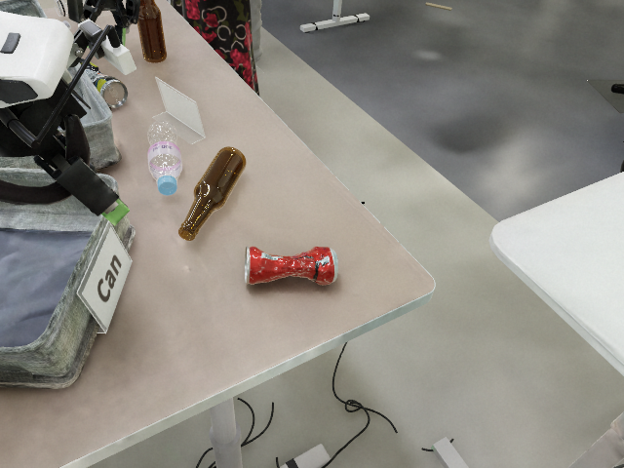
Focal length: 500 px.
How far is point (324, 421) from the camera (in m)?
1.460
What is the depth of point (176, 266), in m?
0.715
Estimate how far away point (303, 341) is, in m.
0.639
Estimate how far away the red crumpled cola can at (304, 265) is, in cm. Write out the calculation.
Real size ~ 12.4 cm
Edges: (244, 265), (338, 265)
Apparent size = 338 - 244 = 94 px
Depth = focal length * real size / apparent size = 500 * 12.4 / 94 = 66.0 cm
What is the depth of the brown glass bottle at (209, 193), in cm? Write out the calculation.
Real size ~ 5.2 cm
Edges: (196, 184), (225, 203)
Apparent size = sqrt((225 - 196)**2 + (203 - 184)**2) = 35 px
Depth = focal length * real size / apparent size = 500 * 5.2 / 35 = 74.3 cm
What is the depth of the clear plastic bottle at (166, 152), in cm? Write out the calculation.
Real size ~ 5.1 cm
Edges: (148, 152), (180, 152)
Apparent size = 180 - 148 = 32 px
Depth = focal length * real size / apparent size = 500 * 5.1 / 32 = 79.7 cm
